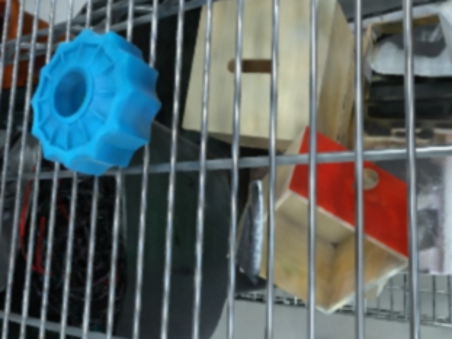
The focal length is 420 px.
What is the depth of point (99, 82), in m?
0.230
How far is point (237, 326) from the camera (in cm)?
94.1
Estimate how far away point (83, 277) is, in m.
0.513
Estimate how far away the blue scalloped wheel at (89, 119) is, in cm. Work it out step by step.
True size ≈ 8.0 cm
Edges: (73, 170), (118, 35)
Apparent size = √((118 - 73)² + (170 - 35)²) = 142 px
Distance from the camera = focal length · true size / apparent size = 420 · 8.0 / 142 = 23.7 cm
